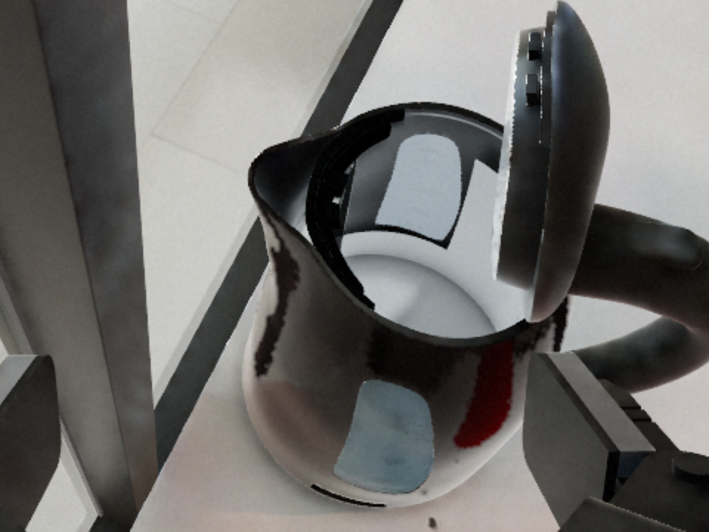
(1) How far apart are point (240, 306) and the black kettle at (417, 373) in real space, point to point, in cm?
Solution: It's about 87.9 cm.
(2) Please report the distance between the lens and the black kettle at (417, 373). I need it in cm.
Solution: Its depth is about 31.5 cm.
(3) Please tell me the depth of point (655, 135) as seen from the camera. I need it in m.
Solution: It's about 0.646 m away.
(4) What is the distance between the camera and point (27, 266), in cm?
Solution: Roughly 39.2 cm.
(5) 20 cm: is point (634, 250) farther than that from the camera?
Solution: yes
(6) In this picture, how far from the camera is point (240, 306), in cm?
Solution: Close to 117.2 cm.
